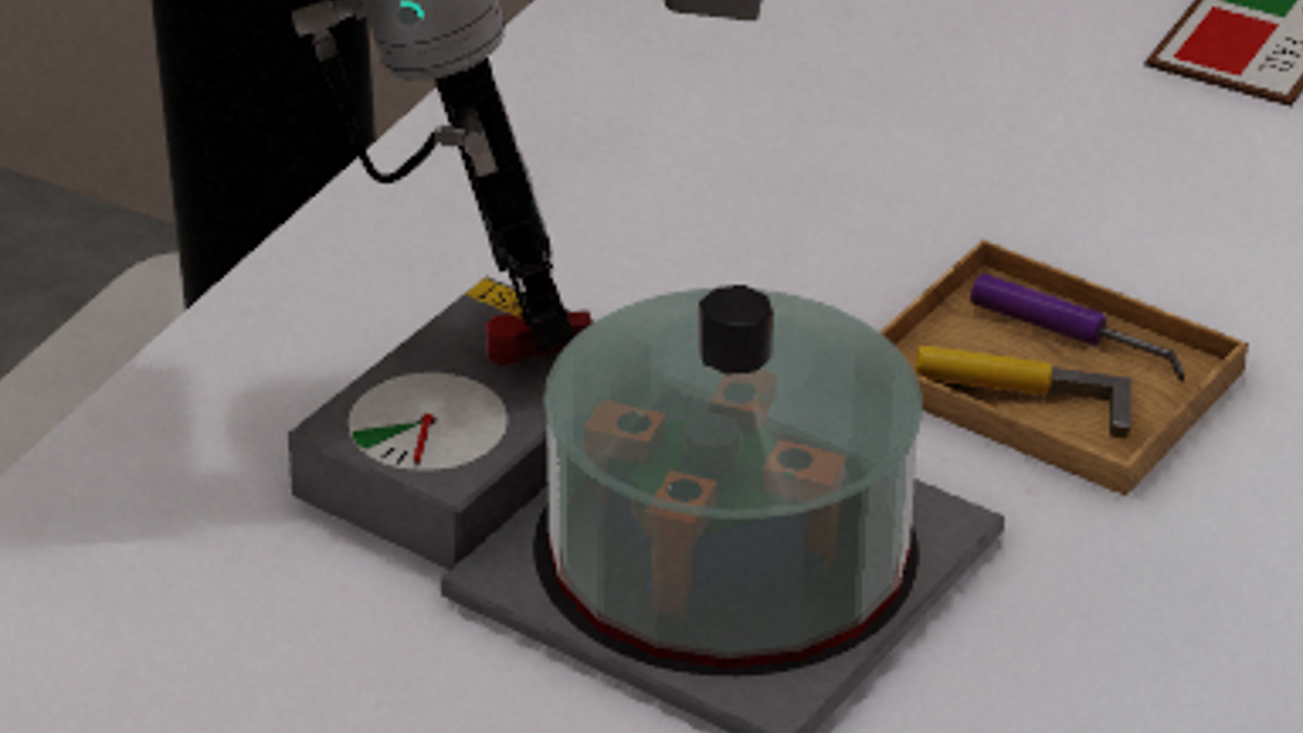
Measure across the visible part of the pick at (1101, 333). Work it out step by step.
Actual span ~ 11.0 cm
Edge pixels: (974, 286), (1180, 362)
Span in pixels = sqrt((1180 - 974)**2 + (362 - 286)**2) = 220 px
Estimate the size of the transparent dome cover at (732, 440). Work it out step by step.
Actual span ~ 16.3 cm
Edge pixels: (732, 285), (732, 667)
Span in pixels = 667 - 285 = 382 px
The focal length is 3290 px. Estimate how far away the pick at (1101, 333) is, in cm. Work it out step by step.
Depth = focal length * actual span / span in pixels = 3290 * 11.0 / 220 = 164.5 cm
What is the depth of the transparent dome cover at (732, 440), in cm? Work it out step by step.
Depth = focal length * actual span / span in pixels = 3290 * 16.3 / 382 = 140.4 cm
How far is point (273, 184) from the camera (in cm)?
200.3
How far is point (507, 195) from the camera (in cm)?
147.4
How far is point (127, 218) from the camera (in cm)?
300.0
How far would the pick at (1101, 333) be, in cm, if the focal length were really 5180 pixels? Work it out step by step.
Depth = focal length * actual span / span in pixels = 5180 * 11.0 / 220 = 259.0 cm
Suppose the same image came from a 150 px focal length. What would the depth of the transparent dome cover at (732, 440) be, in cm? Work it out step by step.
Depth = focal length * actual span / span in pixels = 150 * 16.3 / 382 = 6.4 cm
